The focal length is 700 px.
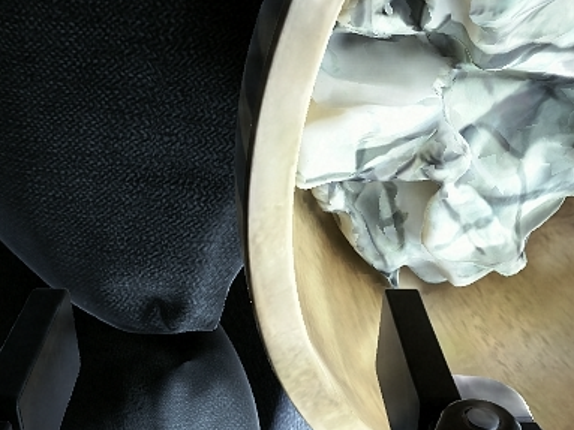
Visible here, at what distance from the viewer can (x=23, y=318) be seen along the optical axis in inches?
5.04

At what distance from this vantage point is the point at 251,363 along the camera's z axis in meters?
0.51

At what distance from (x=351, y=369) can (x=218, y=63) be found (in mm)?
154

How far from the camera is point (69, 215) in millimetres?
346

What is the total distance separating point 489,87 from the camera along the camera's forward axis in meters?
0.32

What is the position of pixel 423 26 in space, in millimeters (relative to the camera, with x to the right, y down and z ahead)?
(53, -73, 281)

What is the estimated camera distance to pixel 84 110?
1.062ft

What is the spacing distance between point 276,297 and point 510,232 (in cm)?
15.3

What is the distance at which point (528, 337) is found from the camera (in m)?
0.37

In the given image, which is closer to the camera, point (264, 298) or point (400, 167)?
point (264, 298)

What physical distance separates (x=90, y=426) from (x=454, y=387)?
33.6 cm

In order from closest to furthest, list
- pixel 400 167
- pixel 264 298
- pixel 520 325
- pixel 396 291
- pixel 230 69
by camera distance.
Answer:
pixel 396 291 < pixel 264 298 < pixel 400 167 < pixel 230 69 < pixel 520 325

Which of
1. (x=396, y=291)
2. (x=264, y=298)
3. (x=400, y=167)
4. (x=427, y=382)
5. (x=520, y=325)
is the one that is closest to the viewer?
(x=427, y=382)

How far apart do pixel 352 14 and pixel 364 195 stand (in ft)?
0.33

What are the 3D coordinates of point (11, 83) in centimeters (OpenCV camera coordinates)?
(-12.8, -6.1, 32.2)

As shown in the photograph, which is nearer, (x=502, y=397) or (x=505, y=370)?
(x=502, y=397)

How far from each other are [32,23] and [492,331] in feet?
0.89

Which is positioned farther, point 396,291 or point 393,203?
point 393,203

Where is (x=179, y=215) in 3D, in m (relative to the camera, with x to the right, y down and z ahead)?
(-0.054, 0.000, 0.346)

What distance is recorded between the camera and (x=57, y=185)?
0.34 meters

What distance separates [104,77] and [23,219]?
0.09m

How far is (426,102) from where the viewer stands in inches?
11.03

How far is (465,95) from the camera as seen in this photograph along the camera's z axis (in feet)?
1.02
